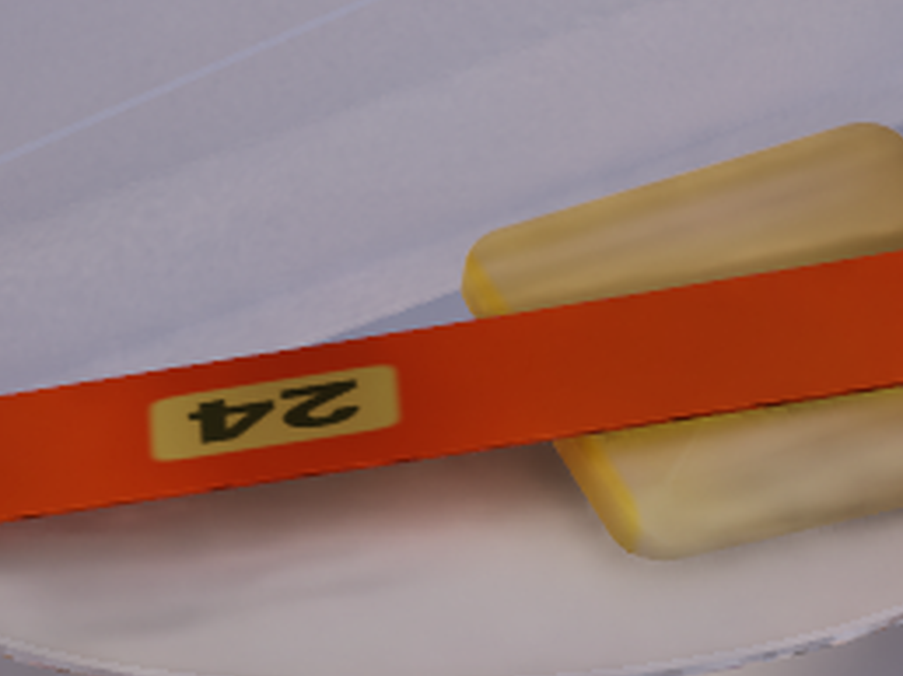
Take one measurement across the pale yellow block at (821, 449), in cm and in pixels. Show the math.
True size ≈ 1.6 cm
Edges: (814, 399), (833, 521)
Apparent size = √((833 − 814)² + (521 − 399)²) = 123 px
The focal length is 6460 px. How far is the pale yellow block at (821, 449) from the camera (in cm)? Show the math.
Distance = focal length × true size ÷ apparent size = 6460 × 1.6 ÷ 123 = 84.0 cm
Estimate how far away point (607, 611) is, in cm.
79.2
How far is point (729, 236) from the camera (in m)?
0.839
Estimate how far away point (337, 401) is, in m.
0.802
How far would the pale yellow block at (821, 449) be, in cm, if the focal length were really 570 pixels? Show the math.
Distance = focal length × true size ÷ apparent size = 570 × 1.6 ÷ 123 = 7.4 cm
